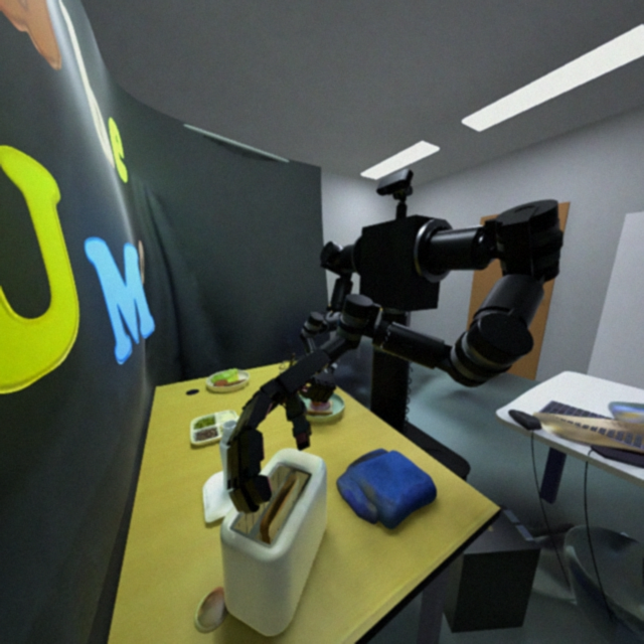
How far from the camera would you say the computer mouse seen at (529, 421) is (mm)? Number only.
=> 884
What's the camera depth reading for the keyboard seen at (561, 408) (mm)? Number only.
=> 999
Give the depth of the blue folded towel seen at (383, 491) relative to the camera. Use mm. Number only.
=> 583
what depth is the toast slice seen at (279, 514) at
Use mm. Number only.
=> 415
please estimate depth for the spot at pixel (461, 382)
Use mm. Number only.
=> 553
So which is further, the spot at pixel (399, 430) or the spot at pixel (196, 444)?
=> spot at pixel (399, 430)
